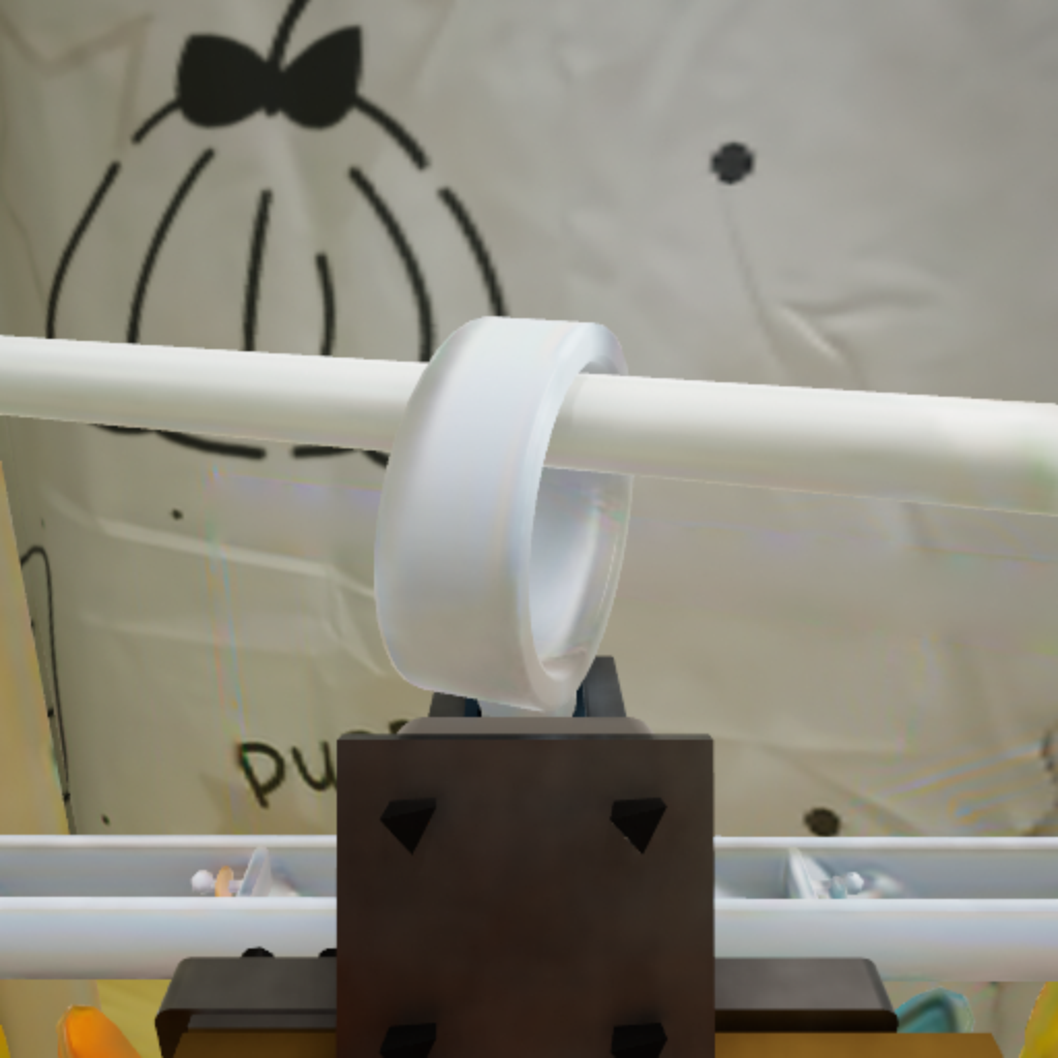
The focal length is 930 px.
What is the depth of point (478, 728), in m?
0.079
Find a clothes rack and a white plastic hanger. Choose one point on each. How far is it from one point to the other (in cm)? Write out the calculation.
Clothes rack: pixel (988, 459), depth ≈ 11.0 cm
White plastic hanger: pixel (517, 532), depth ≈ 10.5 cm
Gap in the image plane ≈ 5.6 cm
Depth gap = 11.0 − 10.5 = 0.5 cm
Distance = √(gap in the image plane² + depth gap²) = √(5.6² + 0.5²) = 5.6 cm
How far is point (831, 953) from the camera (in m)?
0.158
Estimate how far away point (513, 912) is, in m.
0.067
